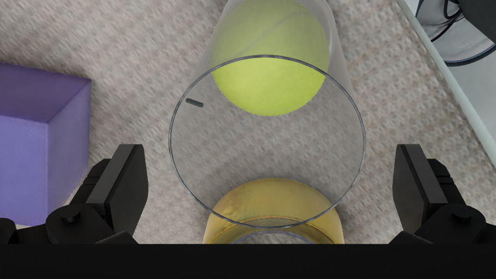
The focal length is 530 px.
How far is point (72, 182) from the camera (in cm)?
34.6
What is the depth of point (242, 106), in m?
0.285
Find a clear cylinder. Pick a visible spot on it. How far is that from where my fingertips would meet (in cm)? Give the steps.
Where the fingertips would meet: at (270, 159), depth ≈ 18.7 cm
Clear cylinder: at (251, 151), depth ≈ 27.1 cm
Ahead = object depth − fingertip depth = 27.1 − 18.7 = 8.4 cm
Right of the fingertips ≈ -1.2 cm
Down from the fingertips ≈ 0.3 cm
Total distance = √(ahead² + right² + down²) = √(8.4² + (-1.2)² + 0.3²) = 8.5 cm
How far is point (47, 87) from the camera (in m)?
0.323
